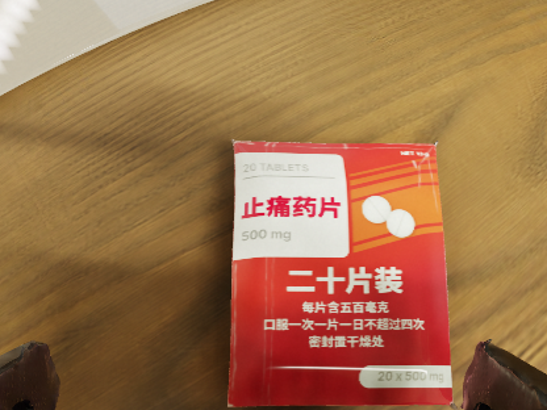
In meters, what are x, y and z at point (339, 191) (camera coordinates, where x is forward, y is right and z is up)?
(0.144, 0.021, 0.004)

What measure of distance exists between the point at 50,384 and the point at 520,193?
18.8 cm

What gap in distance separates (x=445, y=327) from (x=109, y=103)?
0.535 feet

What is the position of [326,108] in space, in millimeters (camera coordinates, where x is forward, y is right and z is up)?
(195, 23, 41)

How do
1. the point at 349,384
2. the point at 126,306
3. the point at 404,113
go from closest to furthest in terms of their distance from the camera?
the point at 349,384
the point at 126,306
the point at 404,113

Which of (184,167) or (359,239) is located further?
(184,167)

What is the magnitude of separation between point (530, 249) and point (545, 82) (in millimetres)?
92

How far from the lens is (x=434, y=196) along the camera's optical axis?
14.7 centimetres

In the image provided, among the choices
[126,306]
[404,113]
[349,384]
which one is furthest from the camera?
[404,113]

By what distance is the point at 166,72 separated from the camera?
0.662ft

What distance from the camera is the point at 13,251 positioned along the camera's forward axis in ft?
0.57

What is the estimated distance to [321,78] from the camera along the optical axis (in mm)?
201

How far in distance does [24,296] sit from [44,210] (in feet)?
0.12

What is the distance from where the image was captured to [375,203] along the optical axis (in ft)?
0.47

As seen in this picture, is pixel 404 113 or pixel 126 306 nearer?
pixel 126 306

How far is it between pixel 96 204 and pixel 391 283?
0.389 feet

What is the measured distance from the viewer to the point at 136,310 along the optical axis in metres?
0.17

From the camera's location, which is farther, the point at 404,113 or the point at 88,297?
the point at 404,113

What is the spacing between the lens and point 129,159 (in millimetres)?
187

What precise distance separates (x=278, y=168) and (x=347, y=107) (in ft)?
0.21

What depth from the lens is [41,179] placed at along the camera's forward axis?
0.18 meters

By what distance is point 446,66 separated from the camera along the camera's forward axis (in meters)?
0.20

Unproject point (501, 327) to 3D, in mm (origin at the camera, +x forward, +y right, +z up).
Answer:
(164, 90, -46)
